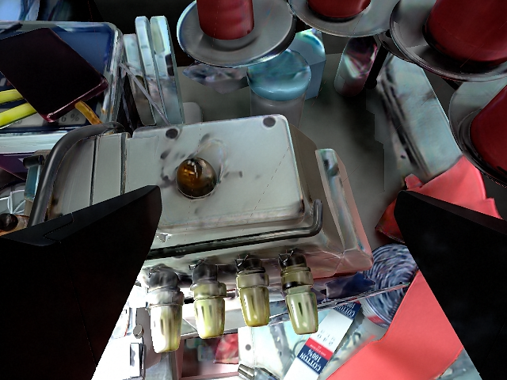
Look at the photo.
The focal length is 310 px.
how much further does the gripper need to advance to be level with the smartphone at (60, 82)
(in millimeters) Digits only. 252
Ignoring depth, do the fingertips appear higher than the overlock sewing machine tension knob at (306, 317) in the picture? Yep.
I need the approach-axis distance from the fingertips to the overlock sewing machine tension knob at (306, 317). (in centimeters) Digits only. 3.4
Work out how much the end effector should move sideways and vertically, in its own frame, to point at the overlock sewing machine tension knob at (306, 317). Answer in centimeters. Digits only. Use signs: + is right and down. [2.3, 9.5]
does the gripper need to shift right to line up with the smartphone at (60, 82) Nope.
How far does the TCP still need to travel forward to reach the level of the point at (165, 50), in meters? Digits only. 0.270
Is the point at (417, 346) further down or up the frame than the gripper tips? Down.
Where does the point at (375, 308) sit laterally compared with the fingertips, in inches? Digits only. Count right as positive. 4.8
